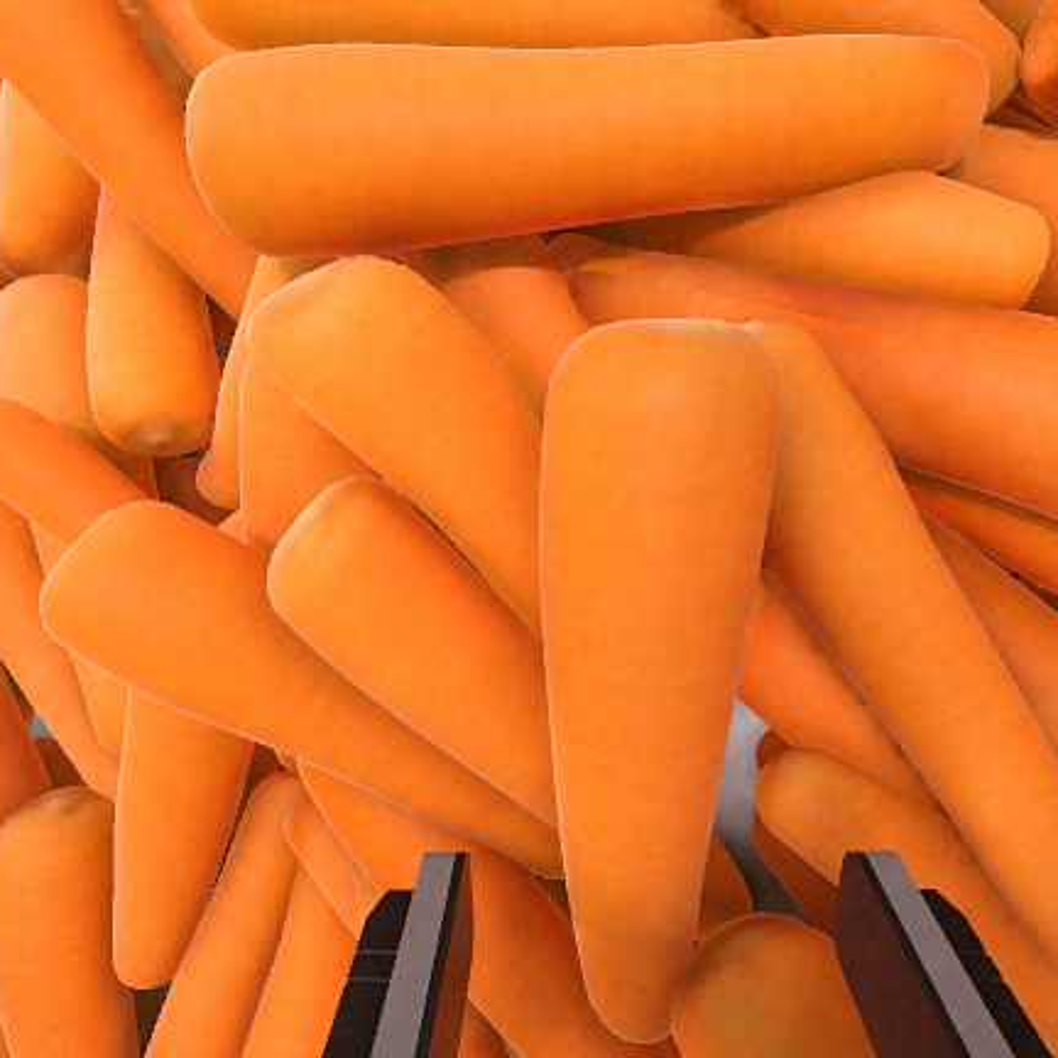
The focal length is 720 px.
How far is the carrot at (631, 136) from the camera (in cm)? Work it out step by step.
Actual span ~ 17.3 cm
Edge pixels: (188, 157), (981, 120)
Apparent span = sqrt((981 - 188)**2 + (157 - 120)**2) = 794 px
Distance from the camera = focal length * actual span / apparent span = 720 * 17.3 / 794 = 15.7 cm
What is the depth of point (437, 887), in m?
0.10
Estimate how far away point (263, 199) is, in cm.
16.2
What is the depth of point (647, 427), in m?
0.13
